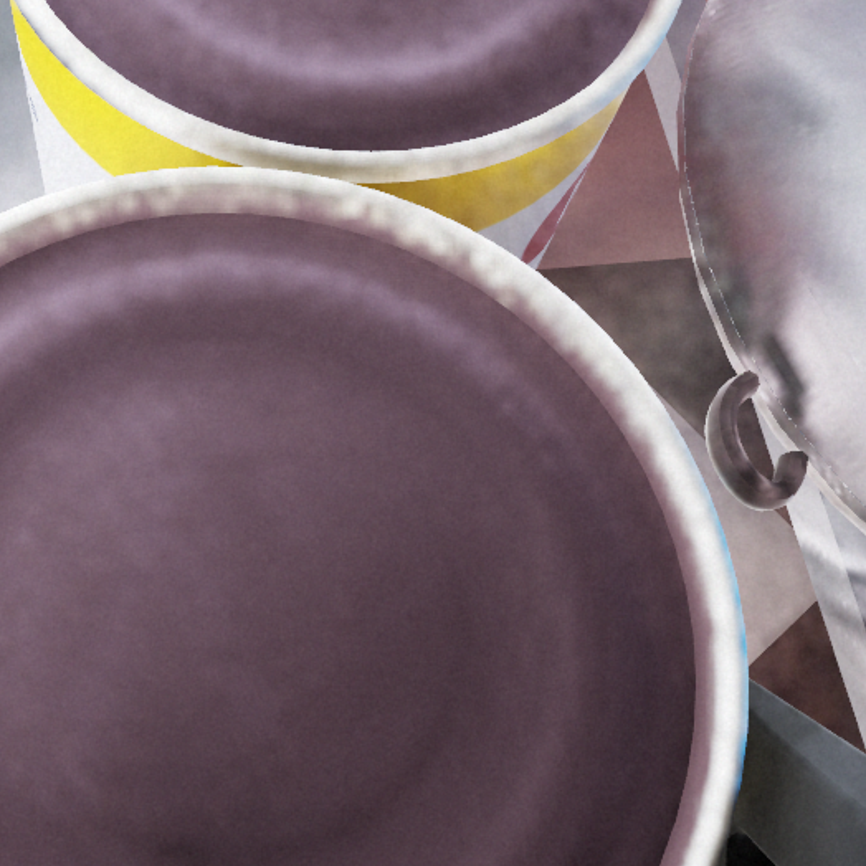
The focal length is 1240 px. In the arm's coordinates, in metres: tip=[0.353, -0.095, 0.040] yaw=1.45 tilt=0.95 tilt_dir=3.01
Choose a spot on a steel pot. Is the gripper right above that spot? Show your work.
Steel pot: pixel (767, 493)
Spot straight below the gripper: (188, 791)
Gap right in the image ≈ 0.170 m
Gap up in the image ≈ 0.107 m
Image right, in the arm's axes = (cos(yaw), sin(yaw)) = (cos(1.45), sin(1.45)) = (0.121, 0.993)
Image up, in the arm's axes = (-sin(yaw), cos(yaw)) = (-0.993, 0.121)
Move = gap right · image right + gap up · image up = 0.170 · (0.121, 0.993) + 0.107 · (-0.993, 0.121) = (-0.086, 0.182) m
New position = tip + move = (0.353, -0.095) + (-0.086, 0.182) = (0.267, 0.087) m
Distance to move = √((-0.086)² + 0.182²) = 0.201 m
Lined up (within 0.02 m)? 0.201 ≥ 0.02, so no
